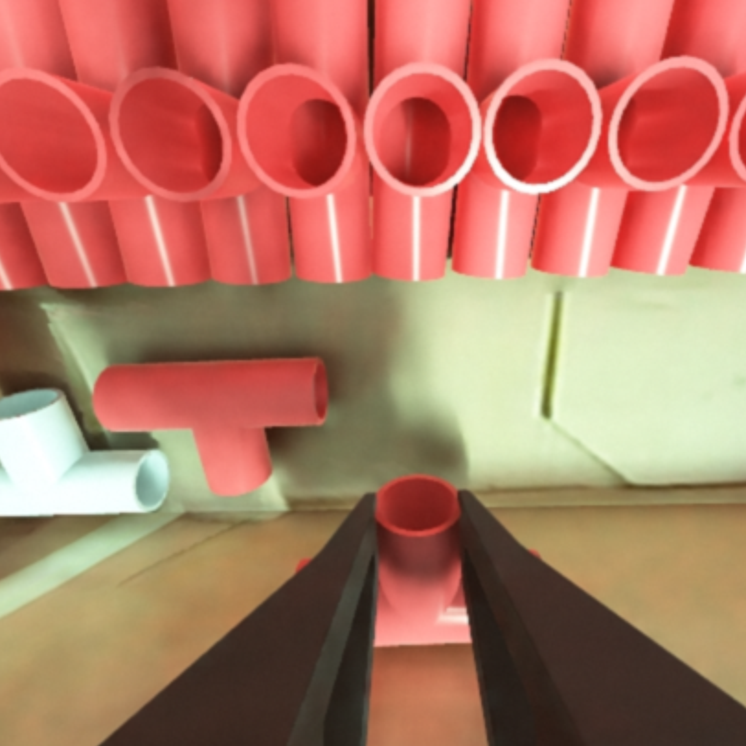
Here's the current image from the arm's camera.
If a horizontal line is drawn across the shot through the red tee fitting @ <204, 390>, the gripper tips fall below it.
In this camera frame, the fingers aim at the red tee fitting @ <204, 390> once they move up.
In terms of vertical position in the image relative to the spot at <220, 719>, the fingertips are further up.
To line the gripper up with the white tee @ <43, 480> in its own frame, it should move 134 millimetres left and 16 millimetres down.
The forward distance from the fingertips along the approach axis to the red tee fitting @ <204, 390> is 34 millimetres.
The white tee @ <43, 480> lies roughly 139 millimetres from the fingertips.
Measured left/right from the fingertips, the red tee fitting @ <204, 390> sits 69 millimetres left.
